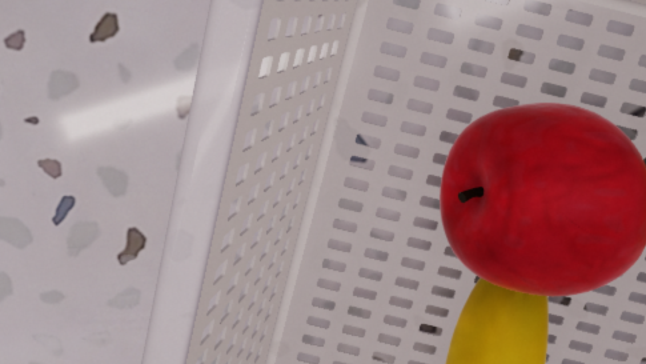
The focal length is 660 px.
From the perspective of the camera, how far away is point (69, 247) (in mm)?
299

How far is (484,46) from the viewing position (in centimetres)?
25.9

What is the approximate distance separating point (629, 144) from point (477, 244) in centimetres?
5.7

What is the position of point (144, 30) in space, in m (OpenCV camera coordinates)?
(-0.072, -0.062, 0.263)

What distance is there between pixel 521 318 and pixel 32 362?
0.738ft

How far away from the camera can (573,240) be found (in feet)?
0.67

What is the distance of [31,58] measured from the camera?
0.27 m

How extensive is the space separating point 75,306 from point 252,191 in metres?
0.10

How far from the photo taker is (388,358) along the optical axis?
1.017 ft

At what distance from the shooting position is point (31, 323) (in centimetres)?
31.3

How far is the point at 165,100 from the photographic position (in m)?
0.27

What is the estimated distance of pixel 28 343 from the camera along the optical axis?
0.32 metres

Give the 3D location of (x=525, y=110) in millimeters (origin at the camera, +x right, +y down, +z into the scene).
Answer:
(68, -25, 221)
